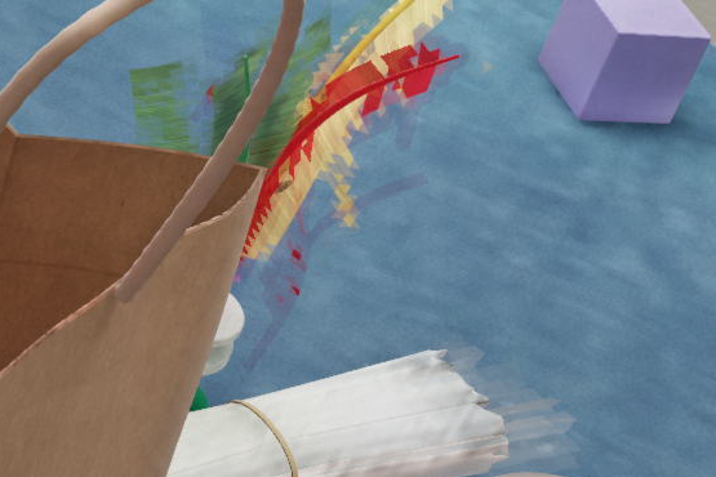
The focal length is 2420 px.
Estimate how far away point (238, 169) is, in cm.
51.5
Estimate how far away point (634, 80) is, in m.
1.128
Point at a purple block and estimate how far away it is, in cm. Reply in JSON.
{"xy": [652, 48], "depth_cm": 111.8}
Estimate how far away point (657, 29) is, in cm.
111.7
